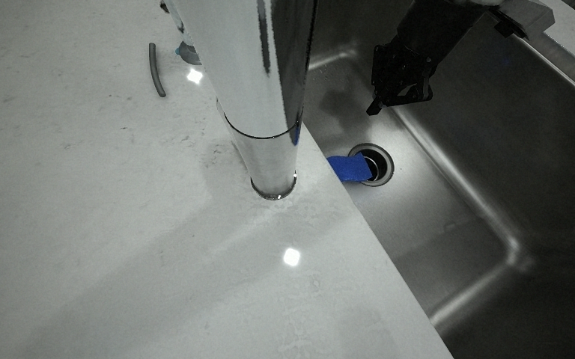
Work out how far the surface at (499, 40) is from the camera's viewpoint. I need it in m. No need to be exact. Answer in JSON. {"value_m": 0.33}
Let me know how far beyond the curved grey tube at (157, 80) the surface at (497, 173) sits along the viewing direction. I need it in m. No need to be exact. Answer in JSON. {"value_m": 0.18}
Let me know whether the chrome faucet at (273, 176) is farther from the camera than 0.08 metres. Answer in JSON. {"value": true}
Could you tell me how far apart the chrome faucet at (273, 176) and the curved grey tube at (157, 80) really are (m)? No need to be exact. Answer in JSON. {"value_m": 0.21}
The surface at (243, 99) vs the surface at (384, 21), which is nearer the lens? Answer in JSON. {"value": "surface at (243, 99)"}
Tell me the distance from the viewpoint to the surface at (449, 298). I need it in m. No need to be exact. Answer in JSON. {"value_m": 0.38}
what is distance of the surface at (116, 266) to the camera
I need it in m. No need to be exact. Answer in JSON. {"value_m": 0.17}
